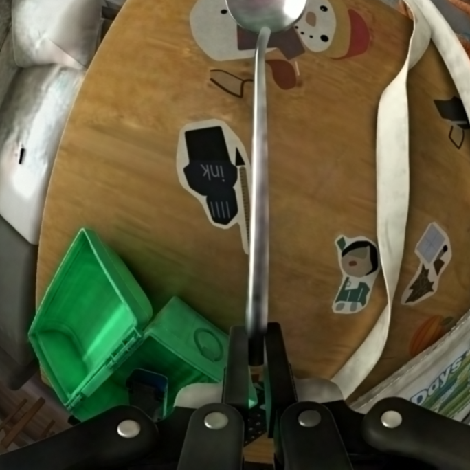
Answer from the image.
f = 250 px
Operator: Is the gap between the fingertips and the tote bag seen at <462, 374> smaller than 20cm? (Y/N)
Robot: N
